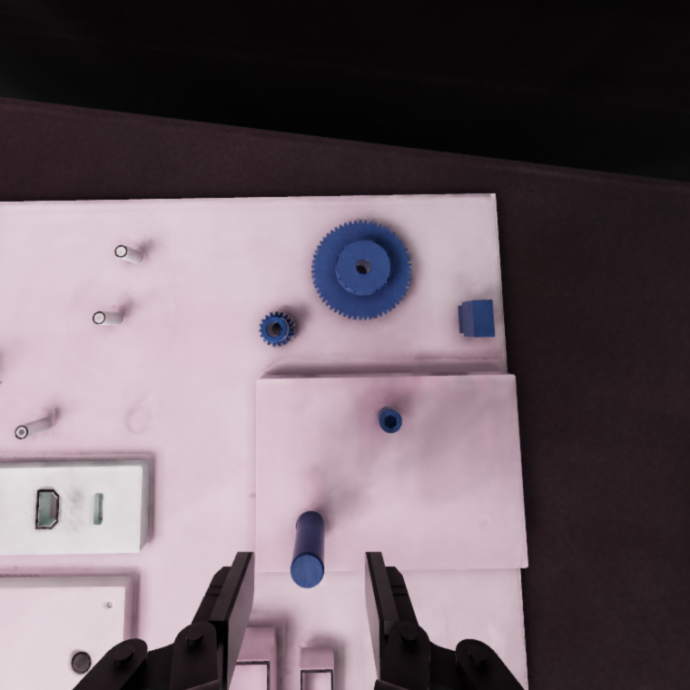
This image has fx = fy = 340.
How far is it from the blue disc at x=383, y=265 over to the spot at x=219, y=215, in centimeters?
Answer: Somewhere around 11.0 centimetres.
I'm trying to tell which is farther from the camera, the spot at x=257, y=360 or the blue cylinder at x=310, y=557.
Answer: That would be the spot at x=257, y=360.
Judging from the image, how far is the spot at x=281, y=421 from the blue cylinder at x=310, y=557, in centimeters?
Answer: I'd say 6.4 centimetres.
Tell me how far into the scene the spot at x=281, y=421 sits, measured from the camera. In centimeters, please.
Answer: Close to 20.1 centimetres.
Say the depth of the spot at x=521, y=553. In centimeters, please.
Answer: About 21.4 centimetres from the camera.
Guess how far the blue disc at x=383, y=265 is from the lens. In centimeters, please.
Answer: The depth is 19.2 centimetres.
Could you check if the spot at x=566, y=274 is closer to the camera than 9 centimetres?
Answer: No
